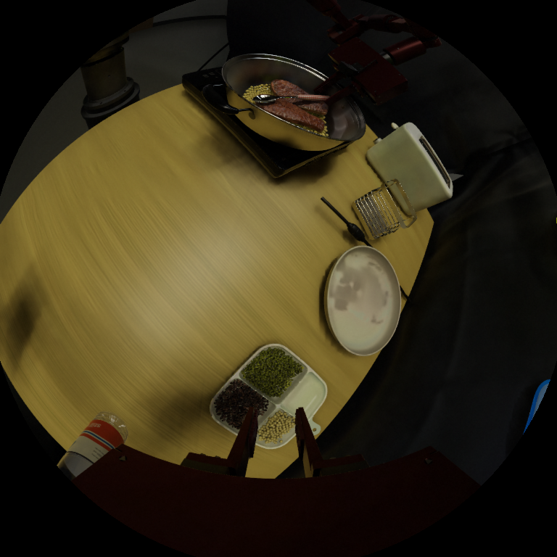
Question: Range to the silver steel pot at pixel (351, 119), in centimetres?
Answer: 29.7 centimetres.

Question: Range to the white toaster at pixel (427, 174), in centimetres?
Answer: 35.0 centimetres.

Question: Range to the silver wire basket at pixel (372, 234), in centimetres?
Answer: 40.2 centimetres.

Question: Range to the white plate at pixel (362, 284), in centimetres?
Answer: 37.9 centimetres.

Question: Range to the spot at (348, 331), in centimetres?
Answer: 35.3 centimetres.

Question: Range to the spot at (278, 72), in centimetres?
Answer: 26.8 centimetres.

